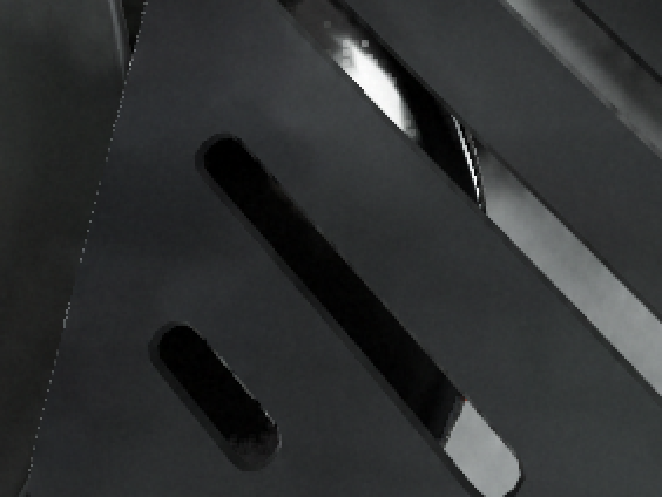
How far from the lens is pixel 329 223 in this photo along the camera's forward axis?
131 mm

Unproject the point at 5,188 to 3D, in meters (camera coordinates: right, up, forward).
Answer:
(-0.039, 0.007, 0.161)

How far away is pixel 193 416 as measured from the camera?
0.412 ft

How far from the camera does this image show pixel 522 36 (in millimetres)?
134

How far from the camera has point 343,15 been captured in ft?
0.519

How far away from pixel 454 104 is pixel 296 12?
0.033 metres

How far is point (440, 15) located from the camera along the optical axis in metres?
0.137

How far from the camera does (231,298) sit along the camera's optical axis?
130 mm

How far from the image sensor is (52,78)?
15.8cm

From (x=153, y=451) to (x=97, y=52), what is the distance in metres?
0.050

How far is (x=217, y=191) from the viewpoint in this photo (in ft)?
0.442

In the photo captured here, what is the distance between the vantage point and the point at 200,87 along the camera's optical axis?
5.49 inches

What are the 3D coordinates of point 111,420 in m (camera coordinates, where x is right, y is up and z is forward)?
(-0.021, -0.016, 0.127)

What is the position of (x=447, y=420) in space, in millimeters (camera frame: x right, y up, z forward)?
(14, -20, 157)
